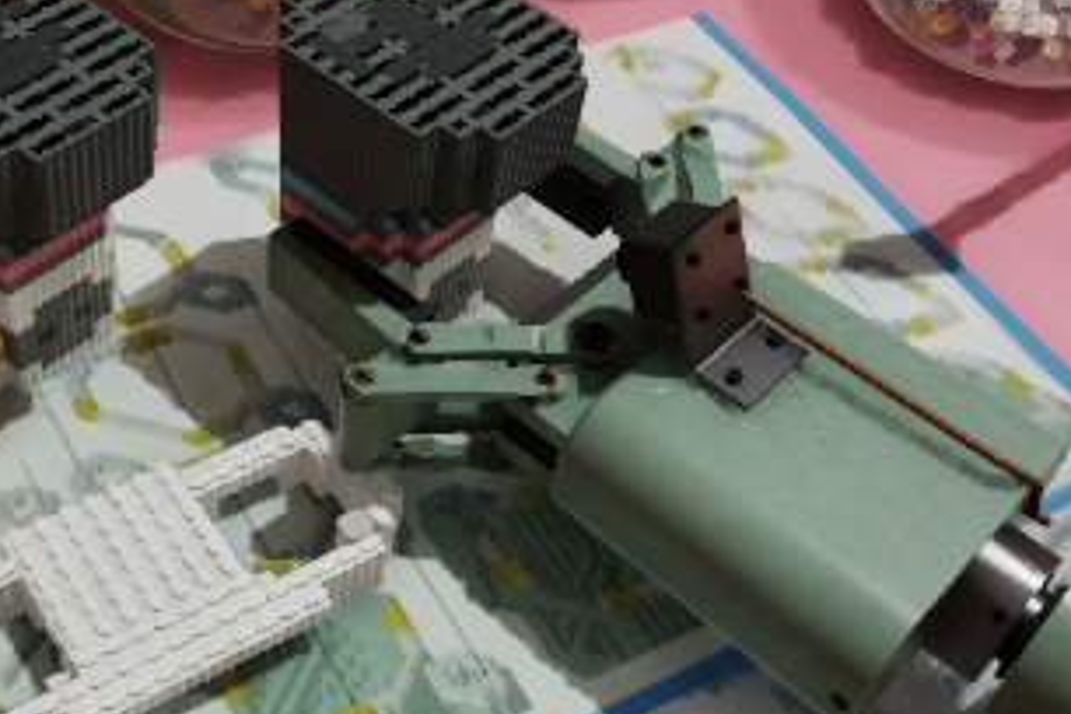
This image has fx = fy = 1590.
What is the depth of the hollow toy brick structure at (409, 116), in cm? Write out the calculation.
Real span ≈ 7.3 cm
Endpoints: (280, 39), (528, 188)
Span in pixels = sqrt((528 - 280)^2 + (188 - 39)^2) = 289 px
Distance = focal length * real span / span in pixels = 1590 * 7.3 / 289 = 40.2 cm
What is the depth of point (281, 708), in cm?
38.9
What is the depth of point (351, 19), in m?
0.410
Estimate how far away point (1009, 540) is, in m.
0.375
